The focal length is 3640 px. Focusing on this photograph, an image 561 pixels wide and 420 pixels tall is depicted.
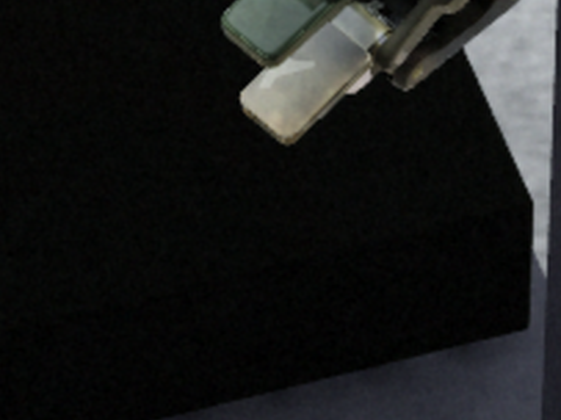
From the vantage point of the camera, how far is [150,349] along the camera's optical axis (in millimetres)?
1798

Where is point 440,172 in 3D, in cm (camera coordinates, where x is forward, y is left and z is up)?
(181.5, -8.0, 1.9)

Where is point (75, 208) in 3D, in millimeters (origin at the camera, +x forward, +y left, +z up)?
(1807, 102, 1)

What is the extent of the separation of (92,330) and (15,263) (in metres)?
0.051

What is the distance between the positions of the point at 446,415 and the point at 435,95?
0.532 ft

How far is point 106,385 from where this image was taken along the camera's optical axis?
5.933 feet

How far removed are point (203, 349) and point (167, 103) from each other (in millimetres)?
132

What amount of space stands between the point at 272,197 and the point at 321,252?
44mm

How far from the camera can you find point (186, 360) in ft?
5.945

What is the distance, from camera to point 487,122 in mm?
1836

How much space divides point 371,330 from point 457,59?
0.483ft

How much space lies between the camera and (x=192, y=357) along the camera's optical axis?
5.944ft

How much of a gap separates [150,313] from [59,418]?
0.082m

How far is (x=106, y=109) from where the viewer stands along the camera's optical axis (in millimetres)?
1850

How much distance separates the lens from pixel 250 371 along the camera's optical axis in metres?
1.833

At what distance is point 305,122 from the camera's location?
1084 millimetres

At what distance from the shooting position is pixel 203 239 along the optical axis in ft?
5.877

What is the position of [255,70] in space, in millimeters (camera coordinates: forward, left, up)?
(1865, 13, 71)
